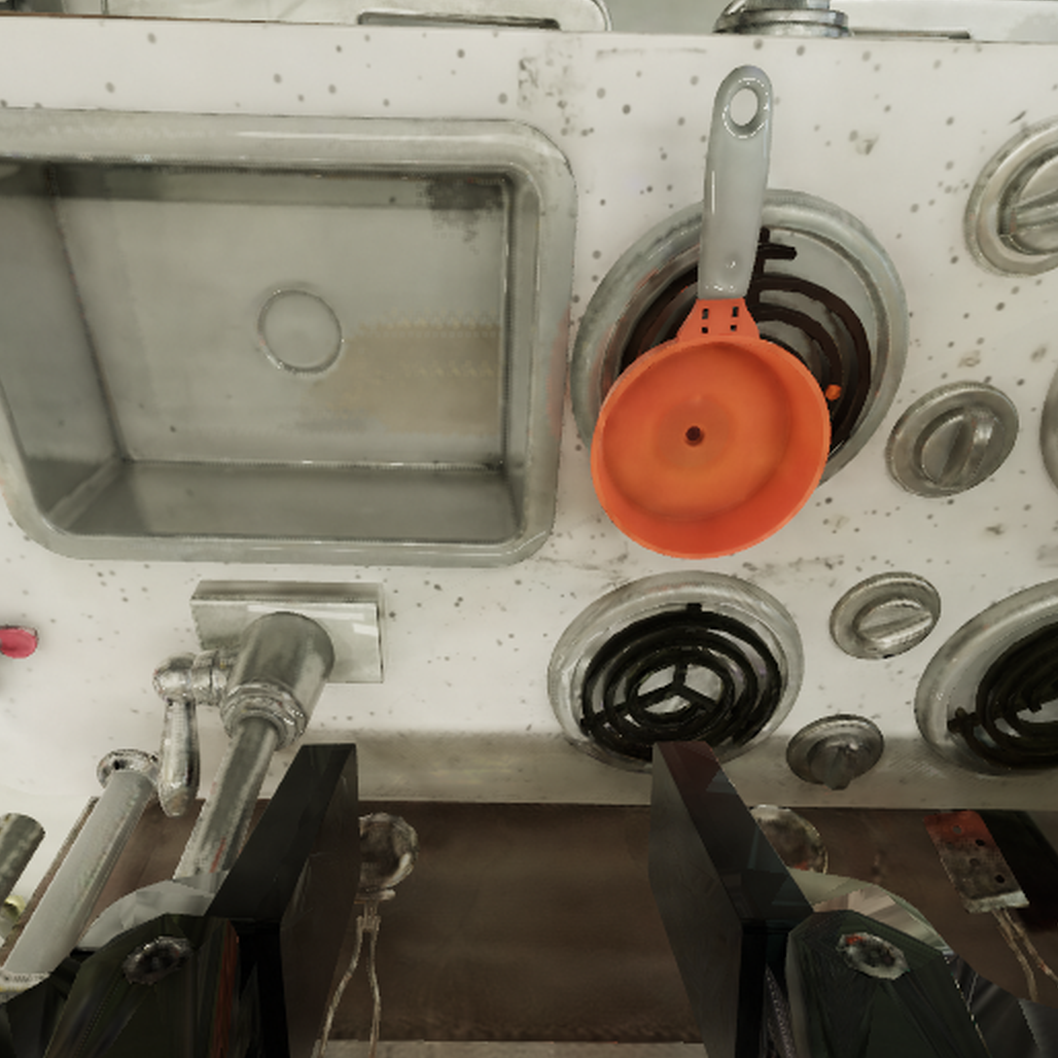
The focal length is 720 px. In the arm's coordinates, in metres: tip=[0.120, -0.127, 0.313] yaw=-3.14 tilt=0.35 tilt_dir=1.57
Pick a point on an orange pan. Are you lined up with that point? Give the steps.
Orange pan: pixel (696, 476)
Going straight down, the gripper lands at: (497, 315)
Gap right in the image ≈ 0.083 m
Gap up in the image ≈ -0.046 m
Image right, in the arm's axes = (cos(yaw), sin(yaw)) = (cos(-3.14), sin(-3.14)) = (-1.000, -0.002)
Image up, in the arm's axes = (-sin(yaw), cos(yaw)) = (0.002, -1.000)
Move = gap right × image right + gap up × image up = 0.083 × (-1.000, -0.002) + (-0.046) × (0.002, -1.000) = (-0.083, 0.046) m
New position = tip + move = (0.120, -0.127) + (-0.083, 0.046) = (0.037, -0.081) m
Distance to move = √((-0.083)² + 0.046²) = 0.095 m
Lined up (within 0.02 m)? 0.095 ≥ 0.02, so no
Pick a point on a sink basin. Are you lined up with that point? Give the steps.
Sink basin: pixel (91, 353)
Going straight down, the gripper lands at: (497, 315)
Gap right in the image ≈ -0.204 m
Gap up in the image ≈ -0.019 m
Image right, in the arm's axes = (cos(yaw), sin(yaw)) = (cos(-3.14), sin(-3.14)) = (-1.000, -0.002)
Image up, in the arm's axes = (-sin(yaw), cos(yaw)) = (0.002, -1.000)
Move = gap right × image right + gap up × image up = -0.204 × (-1.000, -0.002) + (-0.019) × (0.002, -1.000) = (0.204, 0.019) m
New position = tip + move = (0.120, -0.127) + (0.204, 0.019) = (0.324, -0.108) m
Distance to move = √(0.204² + 0.019²) = 0.205 m
Lined up (within 0.02 m)? 0.205 ≥ 0.02, so no
